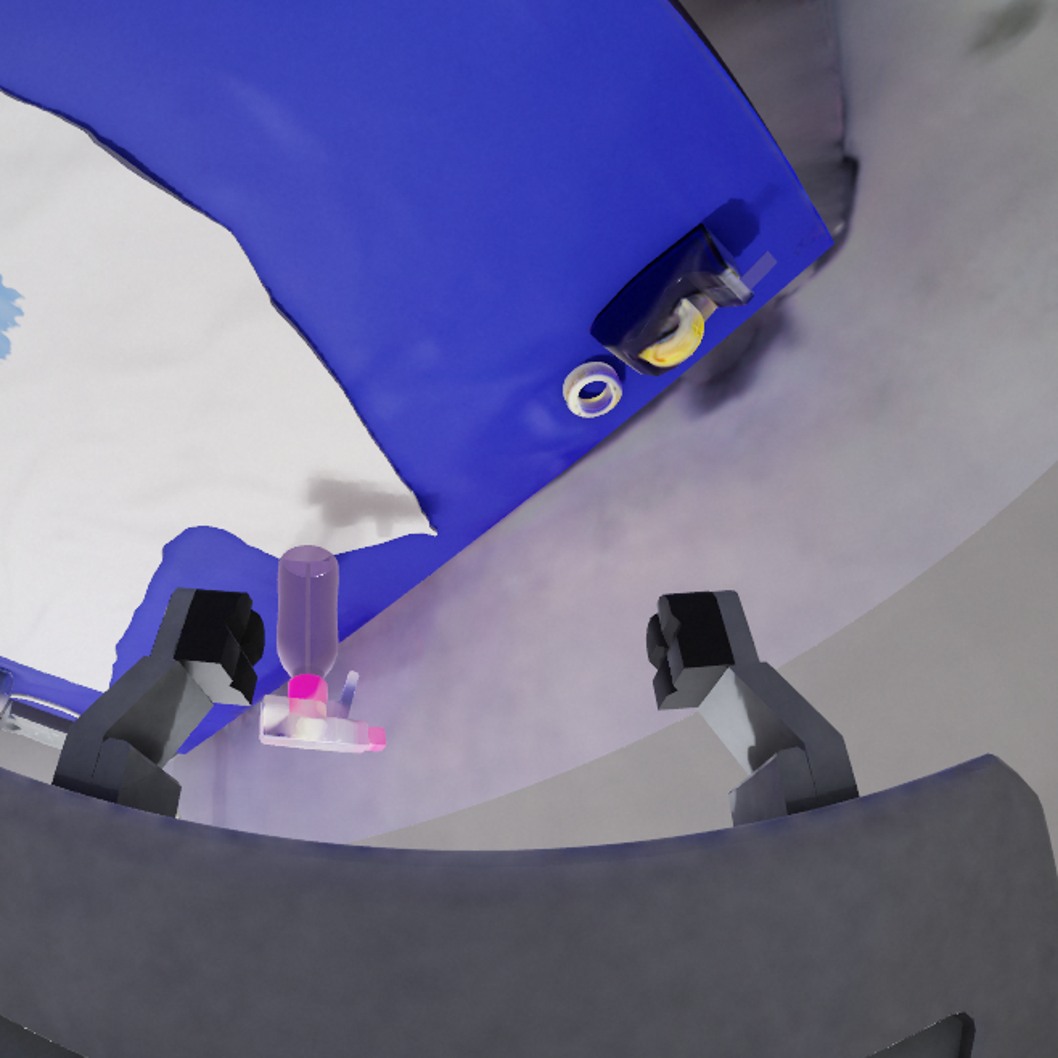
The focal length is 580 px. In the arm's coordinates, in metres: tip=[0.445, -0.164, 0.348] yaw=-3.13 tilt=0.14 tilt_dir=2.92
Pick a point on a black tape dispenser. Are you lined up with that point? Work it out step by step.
Black tape dispenser: at (705, 274)
Spot straight below the gripper: (403, 183)
Offset right in the image ≈ 0.171 m
Offset up in the image ≈ -0.044 m
Image right, in the arm's axes = (cos(yaw), sin(yaw)) = (cos(-3.13), sin(-3.13)) = (-1.000, -0.012)
Image up, in the arm's axes = (-sin(yaw), cos(yaw)) = (0.012, -1.000)
Move = offset right · image right + offset up · image up = 0.171 · (-1.000, -0.012) + (-0.044) · (0.012, -1.000) = (-0.172, 0.042) m
Goal = tip + move = (0.445, -0.164) + (-0.172, 0.042) = (0.273, -0.122) m
Length of the move = √((-0.172)² + 0.042²) = 0.177 m
Lined up (within 0.02 m)? 0.177 ≥ 0.02, so no
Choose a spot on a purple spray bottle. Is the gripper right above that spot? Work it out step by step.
Purple spray bottle: at (319, 568)
Spot straight below the gripper: (403, 183)
Offset right in the image ≈ -0.098 m
Offset up in the image ≈ -0.296 m
Image right, in the arm's axes = (cos(yaw), sin(yaw)) = (cos(-3.13), sin(-3.13)) = (-1.000, -0.012)
Image up, in the arm's axes = (-sin(yaw), cos(yaw)) = (0.012, -1.000)
Move = offset right · image right + offset up · image up = -0.098 · (-1.000, -0.012) + (-0.296) · (0.012, -1.000) = (0.094, 0.297) m
Goal = tip + move = (0.445, -0.164) + (0.094, 0.297) = (0.539, 0.133) m
Length of the move = √(0.094² + 0.297²) = 0.312 m
Lined up (within 0.02 m)? 0.312 ≥ 0.02, so no
